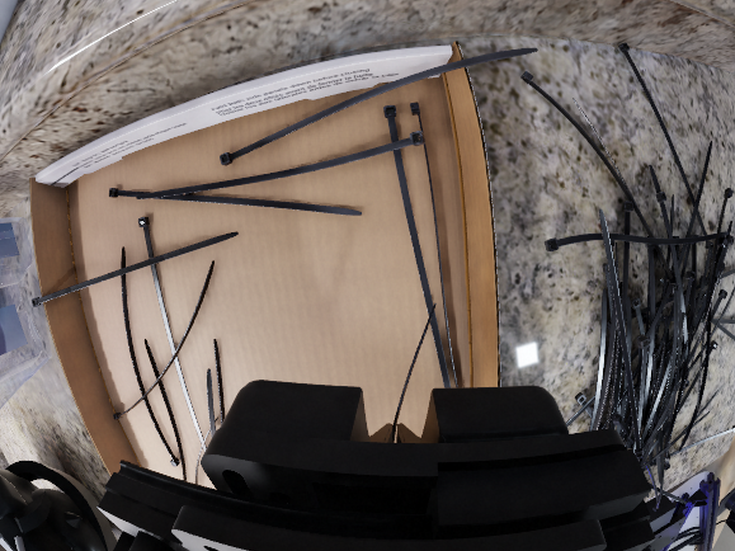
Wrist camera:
**Question:** Is the zip tie at <418, 141> nearer than 10 cm to the camera or not? True or false?
**Answer:** False

**Question:** Do you think the round cooker lid at <67, 511> or point <215, 43> is closer to the camera? Reply in plain English.
**Answer:** For the round cooker lid at <67, 511> versus point <215, 43>, closer to the camera is point <215, 43>.

**Question:** Point <637, 447> is how far from the camera in centimetres? Reply in plain English.
**Answer:** The range from the camera to point <637, 447> is 18.4 cm.

**Question:** How long would a straight line from the zip tie at <418, 141> to point <298, 221> be in centimetres? Reply in plain English.
**Answer:** distance from the zip tie at <418, 141> to point <298, 221> is roughly 8.7 cm

**Question:** Camera-to-point <298, 221> range in centimetres? Reply in plain English.
**Answer:** From where the picture was taken, point <298, 221> is about 20.7 cm away.

**Question:** Judge whether point <731, 184> lies more than 40 cm away from the camera. True or false?
**Answer:** False

**Question:** Camera distance of point <503, 252> in centimetres? Reply in plain English.
**Answer:** Point <503, 252> is at a depth of 20.5 cm.

